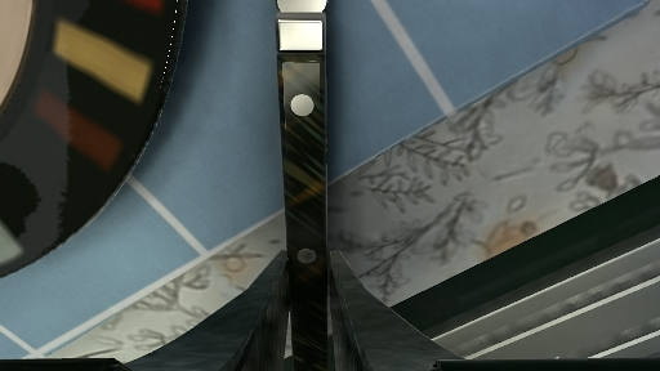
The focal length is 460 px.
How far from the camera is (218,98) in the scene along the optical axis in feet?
0.394

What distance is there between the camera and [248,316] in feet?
0.292

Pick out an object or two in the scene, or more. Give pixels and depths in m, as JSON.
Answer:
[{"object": "dark handled utensil", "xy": [311, 275], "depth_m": 0.137}]

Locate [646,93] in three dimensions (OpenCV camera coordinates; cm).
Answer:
(8.6, -2.5, 12.6)

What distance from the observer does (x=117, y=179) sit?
0.110m

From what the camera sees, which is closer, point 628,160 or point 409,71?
point 409,71

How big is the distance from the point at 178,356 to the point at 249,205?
0.228 ft

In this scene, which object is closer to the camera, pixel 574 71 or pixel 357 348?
pixel 357 348

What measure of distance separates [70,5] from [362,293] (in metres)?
0.085

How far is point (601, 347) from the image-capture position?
19.7 centimetres

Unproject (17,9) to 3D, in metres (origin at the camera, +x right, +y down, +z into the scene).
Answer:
(-0.068, -0.038, 0.101)

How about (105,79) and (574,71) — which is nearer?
(105,79)

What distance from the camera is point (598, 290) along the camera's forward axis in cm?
18.2

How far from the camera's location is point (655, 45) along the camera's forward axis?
0.119 m

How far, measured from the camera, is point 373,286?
162 millimetres

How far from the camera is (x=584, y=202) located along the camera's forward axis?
0.475 ft

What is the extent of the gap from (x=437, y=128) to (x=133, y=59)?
3.14 inches

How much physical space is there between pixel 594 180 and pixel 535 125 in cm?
2.9
